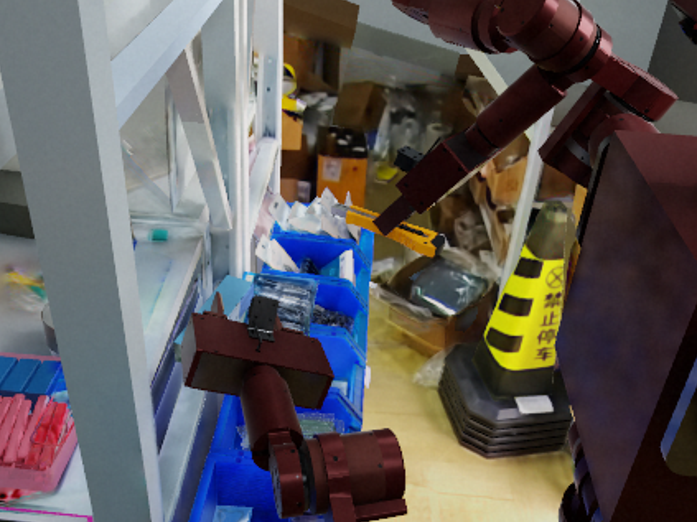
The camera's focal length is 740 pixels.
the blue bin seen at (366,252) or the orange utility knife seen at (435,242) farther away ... the blue bin
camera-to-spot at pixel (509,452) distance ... 2148 mm
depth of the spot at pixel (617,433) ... 716 mm
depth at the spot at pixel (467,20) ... 788 mm
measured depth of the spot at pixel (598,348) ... 788 mm
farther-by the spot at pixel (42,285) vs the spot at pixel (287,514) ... 321 mm
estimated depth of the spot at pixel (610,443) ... 731 mm
